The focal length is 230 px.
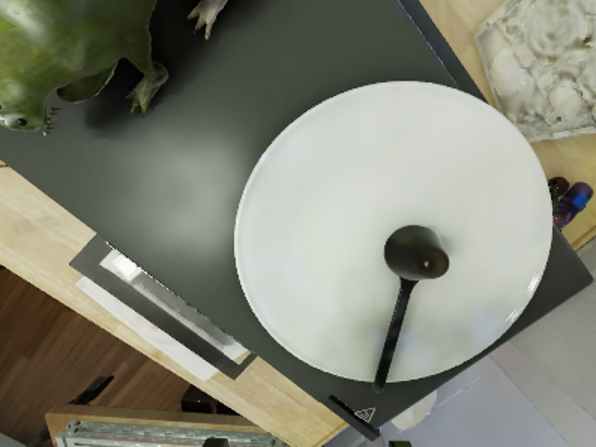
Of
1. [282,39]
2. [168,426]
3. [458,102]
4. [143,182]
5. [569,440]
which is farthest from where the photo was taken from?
[569,440]

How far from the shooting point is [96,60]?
0.368 ft

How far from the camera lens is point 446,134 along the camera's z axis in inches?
4.56

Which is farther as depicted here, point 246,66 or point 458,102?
point 246,66

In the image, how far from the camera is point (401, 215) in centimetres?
13.3

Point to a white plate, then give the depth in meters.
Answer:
(488,189), 0.120 meters

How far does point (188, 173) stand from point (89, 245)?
29.1 cm

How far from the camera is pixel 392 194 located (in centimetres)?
13.2

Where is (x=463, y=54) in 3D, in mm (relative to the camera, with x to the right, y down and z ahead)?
(212, -208, 294)

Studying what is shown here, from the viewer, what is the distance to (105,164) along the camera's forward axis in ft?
0.510

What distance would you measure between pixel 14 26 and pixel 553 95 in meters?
0.382

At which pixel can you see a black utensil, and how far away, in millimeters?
(404, 249), 118 millimeters

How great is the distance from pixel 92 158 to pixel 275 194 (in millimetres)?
110

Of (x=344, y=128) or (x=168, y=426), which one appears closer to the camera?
(x=344, y=128)

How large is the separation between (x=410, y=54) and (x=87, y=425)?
875 millimetres

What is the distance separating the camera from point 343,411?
173mm

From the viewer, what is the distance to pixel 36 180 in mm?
162

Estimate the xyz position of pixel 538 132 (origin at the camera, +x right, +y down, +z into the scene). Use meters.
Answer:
(0.288, -0.106, 0.257)

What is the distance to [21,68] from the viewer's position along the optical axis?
0.101 m
